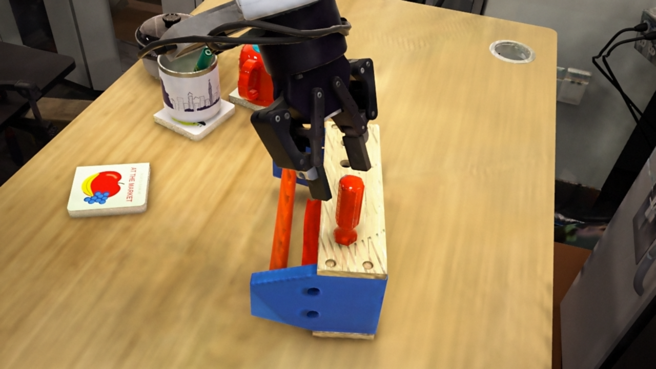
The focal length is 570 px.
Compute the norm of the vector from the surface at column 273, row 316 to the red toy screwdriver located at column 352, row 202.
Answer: about 169 millimeters
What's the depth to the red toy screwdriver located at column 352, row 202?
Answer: about 549 millimeters
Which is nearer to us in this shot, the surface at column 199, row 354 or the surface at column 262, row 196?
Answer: the surface at column 199, row 354
